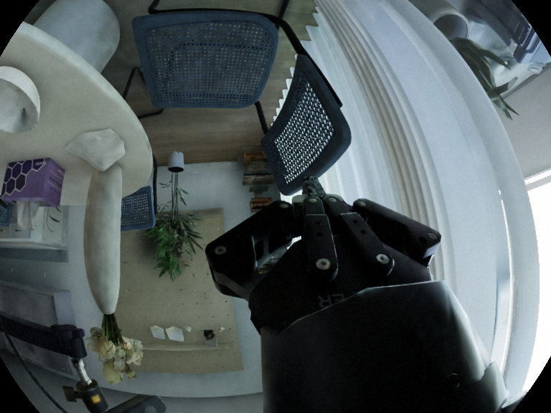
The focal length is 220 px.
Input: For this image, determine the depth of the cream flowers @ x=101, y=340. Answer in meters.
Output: approx. 0.357 m
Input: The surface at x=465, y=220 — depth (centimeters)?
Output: approx. 27.0 cm
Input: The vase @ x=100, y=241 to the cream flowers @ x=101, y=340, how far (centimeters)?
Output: approx. 27.3 cm
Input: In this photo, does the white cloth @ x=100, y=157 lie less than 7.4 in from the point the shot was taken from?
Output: no
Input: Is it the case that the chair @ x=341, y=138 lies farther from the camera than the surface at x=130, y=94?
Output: no
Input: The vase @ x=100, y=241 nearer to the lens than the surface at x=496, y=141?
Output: no
